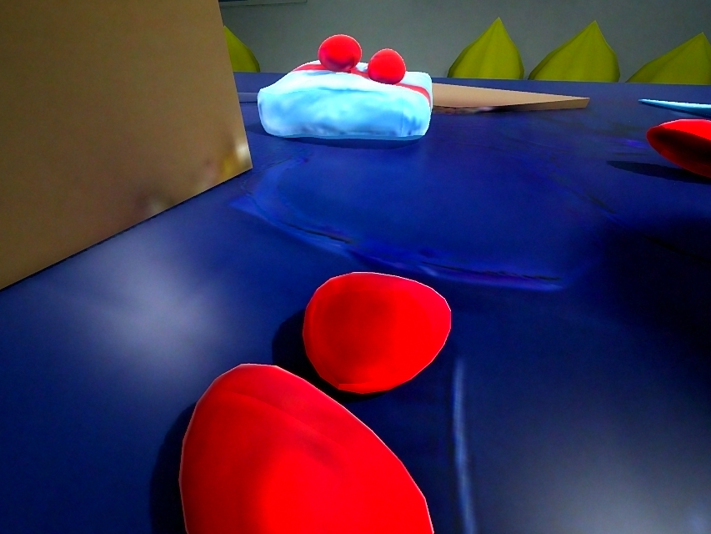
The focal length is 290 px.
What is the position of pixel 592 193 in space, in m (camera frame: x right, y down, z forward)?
(0.200, -0.063, 0.260)

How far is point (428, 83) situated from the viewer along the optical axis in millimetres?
412

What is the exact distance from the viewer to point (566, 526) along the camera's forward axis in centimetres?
8.6

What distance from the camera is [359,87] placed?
1.083 feet

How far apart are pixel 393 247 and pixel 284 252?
70 millimetres

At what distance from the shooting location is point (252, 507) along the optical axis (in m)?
0.062

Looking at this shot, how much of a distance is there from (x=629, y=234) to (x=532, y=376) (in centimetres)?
15.7

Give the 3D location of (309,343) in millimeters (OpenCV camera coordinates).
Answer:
(-18, 29, 109)

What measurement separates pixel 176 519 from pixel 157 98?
23.8 cm

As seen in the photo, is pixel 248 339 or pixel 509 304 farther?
pixel 509 304

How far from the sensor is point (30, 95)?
0.464 ft

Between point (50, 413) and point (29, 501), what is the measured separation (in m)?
0.030

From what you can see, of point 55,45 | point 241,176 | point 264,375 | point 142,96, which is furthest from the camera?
point 241,176

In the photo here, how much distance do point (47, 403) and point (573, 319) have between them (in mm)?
228

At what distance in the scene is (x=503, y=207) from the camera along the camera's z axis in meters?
0.238

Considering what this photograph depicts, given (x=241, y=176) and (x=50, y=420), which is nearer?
(x=50, y=420)

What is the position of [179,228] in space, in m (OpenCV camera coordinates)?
(-0.129, -0.028, 0.206)

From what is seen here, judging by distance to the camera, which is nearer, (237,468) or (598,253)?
(237,468)

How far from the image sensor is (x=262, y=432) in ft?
0.233

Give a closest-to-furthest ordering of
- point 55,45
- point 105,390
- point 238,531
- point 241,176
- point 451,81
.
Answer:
point 238,531 → point 105,390 → point 55,45 → point 241,176 → point 451,81

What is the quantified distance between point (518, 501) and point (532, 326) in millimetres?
76

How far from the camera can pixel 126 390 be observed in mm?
111

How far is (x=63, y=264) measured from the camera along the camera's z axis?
171mm
